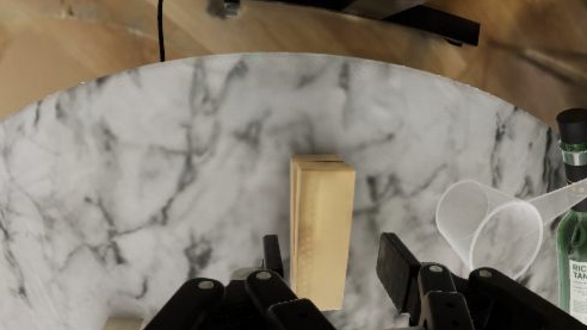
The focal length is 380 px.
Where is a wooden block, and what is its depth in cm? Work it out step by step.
Location: (326, 243)
Edge pixels: (294, 235), (349, 237)
Span in pixels = √((349 - 294)² + (237 - 235)²) = 55 px
Actual span ≈ 2.6 cm
Distance = focal length × actual span / span in pixels = 380 × 2.6 / 55 = 18.0 cm
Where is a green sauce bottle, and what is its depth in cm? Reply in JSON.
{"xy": [580, 234], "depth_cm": 18.0}
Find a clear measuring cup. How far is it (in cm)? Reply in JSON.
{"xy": [506, 230], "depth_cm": 18.6}
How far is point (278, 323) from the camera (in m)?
0.093
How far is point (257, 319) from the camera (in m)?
0.118
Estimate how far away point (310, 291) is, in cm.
18.5
